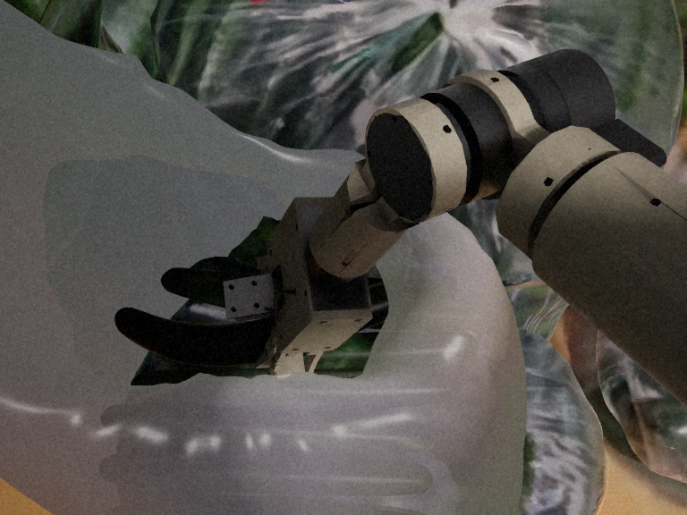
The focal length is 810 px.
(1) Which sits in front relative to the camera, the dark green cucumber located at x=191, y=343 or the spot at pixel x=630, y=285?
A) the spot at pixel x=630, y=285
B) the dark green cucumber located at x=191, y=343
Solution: A)
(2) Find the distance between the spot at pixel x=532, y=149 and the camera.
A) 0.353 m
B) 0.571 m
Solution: A)
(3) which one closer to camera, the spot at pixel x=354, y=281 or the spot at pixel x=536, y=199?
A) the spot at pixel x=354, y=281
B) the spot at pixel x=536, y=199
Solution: B)
